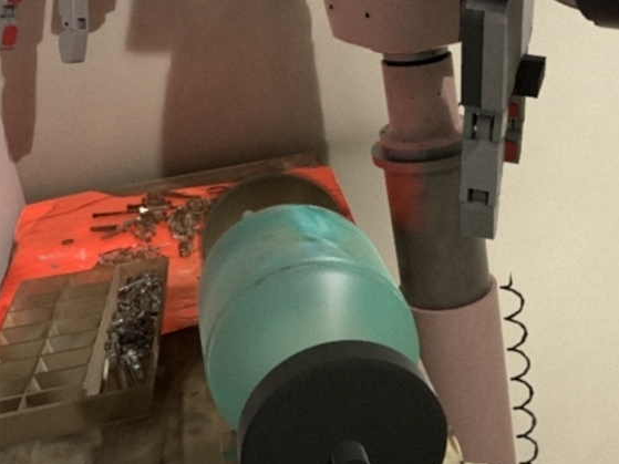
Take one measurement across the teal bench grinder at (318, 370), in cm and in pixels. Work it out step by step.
Actual span: about 17.7 cm
Edges: (208, 385), (418, 358)
Apparent span = sqrt((418 - 208)^2 + (385 - 358)^2) = 212 px
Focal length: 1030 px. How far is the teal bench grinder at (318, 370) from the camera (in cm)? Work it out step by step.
Distance = focal length * actual span / apparent span = 1030 * 17.7 / 212 = 86.0 cm
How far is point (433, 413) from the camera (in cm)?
74.7
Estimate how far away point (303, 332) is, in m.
0.810
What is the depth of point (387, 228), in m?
1.987
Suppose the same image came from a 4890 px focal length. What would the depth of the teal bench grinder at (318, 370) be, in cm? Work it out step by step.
Distance = focal length * actual span / apparent span = 4890 * 17.7 / 212 = 408.3 cm
